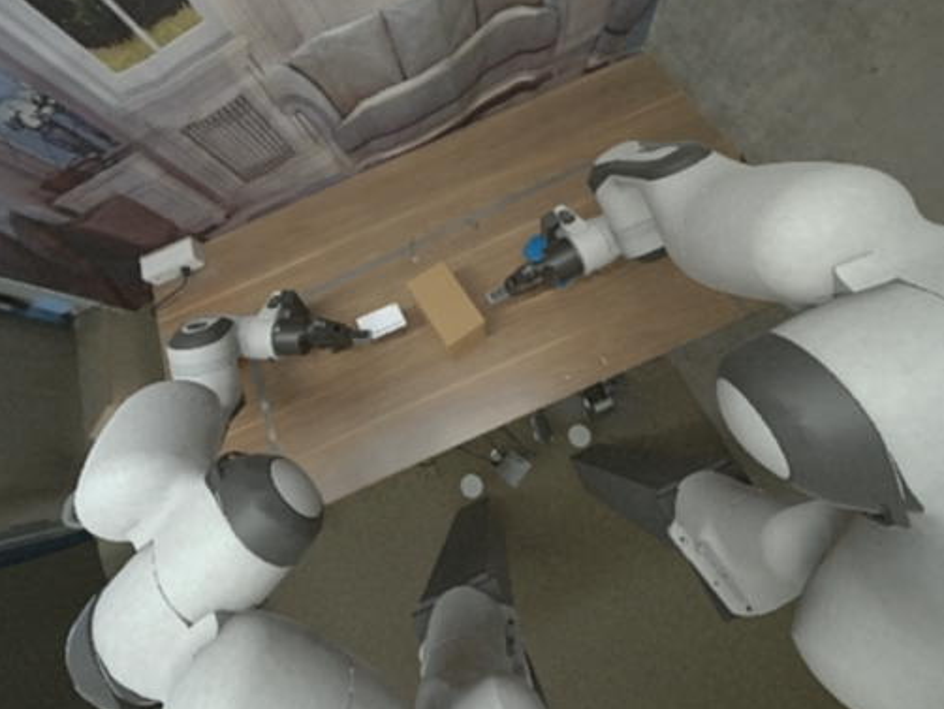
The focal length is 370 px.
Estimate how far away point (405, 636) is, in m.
1.410
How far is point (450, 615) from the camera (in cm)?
62.3
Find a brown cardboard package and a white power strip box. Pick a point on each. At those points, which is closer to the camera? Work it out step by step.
Brown cardboard package: pixel (440, 307), depth ≈ 71.0 cm
White power strip box: pixel (188, 252), depth ≈ 94.5 cm
Depths: 71.0 < 94.5
Closer: brown cardboard package
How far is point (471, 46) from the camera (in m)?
0.820
